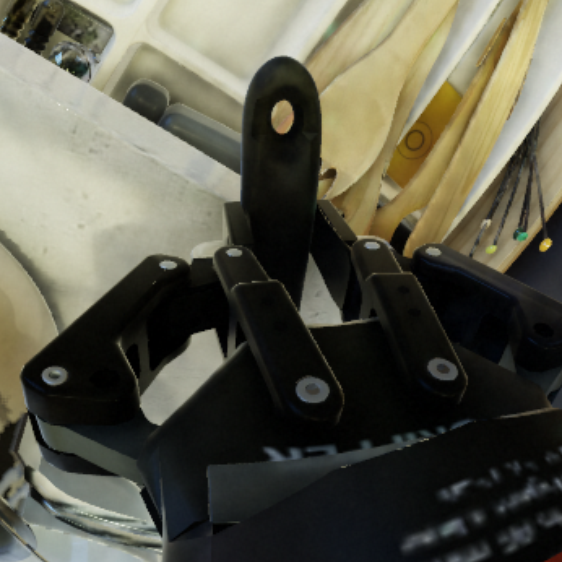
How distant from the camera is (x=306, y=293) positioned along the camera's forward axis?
210 millimetres

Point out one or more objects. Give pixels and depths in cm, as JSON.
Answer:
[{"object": "black spatula", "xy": [265, 159], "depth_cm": 14.2}, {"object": "wooden turner", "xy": [380, 7], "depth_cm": 24.5}, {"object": "wooden spatula", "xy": [502, 106], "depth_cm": 30.3}]

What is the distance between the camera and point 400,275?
11.1 centimetres

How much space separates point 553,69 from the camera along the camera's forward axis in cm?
29.3

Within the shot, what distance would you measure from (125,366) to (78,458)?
24mm

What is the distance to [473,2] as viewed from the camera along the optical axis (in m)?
0.257

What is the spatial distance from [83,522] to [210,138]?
9.01 inches

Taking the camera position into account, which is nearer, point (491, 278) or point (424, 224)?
point (491, 278)

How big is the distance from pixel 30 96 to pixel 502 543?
17.2 cm

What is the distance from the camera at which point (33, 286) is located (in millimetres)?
167

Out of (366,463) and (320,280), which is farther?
(320,280)

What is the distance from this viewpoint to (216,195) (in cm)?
17.1

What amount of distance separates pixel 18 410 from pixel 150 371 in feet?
0.224

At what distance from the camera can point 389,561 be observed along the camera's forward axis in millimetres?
36

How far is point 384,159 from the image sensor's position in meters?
0.290

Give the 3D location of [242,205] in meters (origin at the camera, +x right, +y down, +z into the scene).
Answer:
(-0.013, -0.027, 0.156)

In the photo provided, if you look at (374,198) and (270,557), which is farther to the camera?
(374,198)

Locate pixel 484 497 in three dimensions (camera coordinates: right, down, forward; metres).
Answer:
(0.020, 0.022, 0.039)
